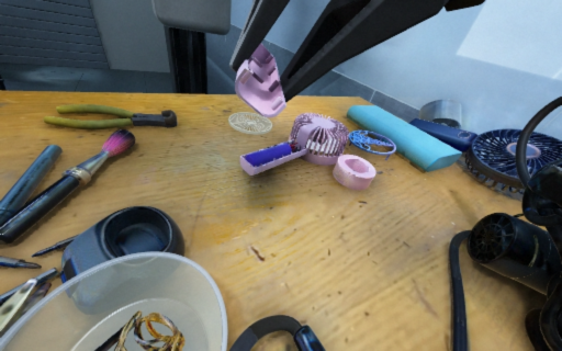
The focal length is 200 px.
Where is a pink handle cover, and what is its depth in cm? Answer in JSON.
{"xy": [263, 95], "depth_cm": 10.5}
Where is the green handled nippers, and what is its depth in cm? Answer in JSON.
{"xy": [160, 119], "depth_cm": 23.1}
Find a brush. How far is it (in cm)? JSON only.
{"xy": [33, 211], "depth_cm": 11.8}
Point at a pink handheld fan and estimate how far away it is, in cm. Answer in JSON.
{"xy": [323, 128], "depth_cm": 22.9}
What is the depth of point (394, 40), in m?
0.460
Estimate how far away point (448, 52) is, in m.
0.385
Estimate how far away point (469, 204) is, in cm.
23.6
